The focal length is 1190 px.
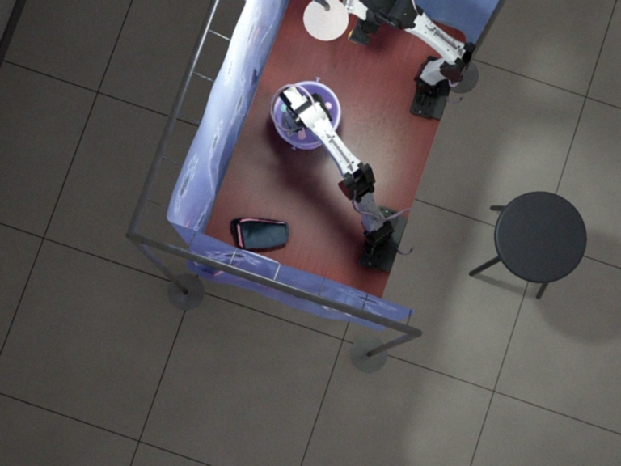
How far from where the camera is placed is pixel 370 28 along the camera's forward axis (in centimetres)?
348.2

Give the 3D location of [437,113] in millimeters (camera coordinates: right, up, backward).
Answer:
(411, 385, -3841)

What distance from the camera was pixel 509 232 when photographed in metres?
4.10

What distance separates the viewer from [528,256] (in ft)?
13.41

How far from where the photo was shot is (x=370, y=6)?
336.6cm

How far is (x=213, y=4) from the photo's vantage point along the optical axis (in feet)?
9.62

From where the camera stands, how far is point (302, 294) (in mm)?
2841

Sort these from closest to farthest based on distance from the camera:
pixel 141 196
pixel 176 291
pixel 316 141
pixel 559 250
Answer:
pixel 141 196 → pixel 316 141 → pixel 559 250 → pixel 176 291

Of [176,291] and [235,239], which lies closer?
[235,239]

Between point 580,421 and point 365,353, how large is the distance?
0.85 meters

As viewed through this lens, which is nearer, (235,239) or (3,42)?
(235,239)

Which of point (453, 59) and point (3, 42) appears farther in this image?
point (3, 42)

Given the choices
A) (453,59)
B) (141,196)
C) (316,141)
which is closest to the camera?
(141,196)

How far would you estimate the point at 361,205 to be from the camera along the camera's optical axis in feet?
11.49

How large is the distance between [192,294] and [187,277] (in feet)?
0.21

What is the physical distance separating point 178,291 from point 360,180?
1301 millimetres

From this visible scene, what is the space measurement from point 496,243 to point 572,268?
27.0cm

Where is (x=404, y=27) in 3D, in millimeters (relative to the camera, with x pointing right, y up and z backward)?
(265, 577, -3348)

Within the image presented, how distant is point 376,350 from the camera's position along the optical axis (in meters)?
4.00

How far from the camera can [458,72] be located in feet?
11.17

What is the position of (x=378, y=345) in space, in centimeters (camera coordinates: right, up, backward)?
(25.4, -42.5, -448.3)

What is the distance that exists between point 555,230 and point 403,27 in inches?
43.51

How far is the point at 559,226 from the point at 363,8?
1.15 m
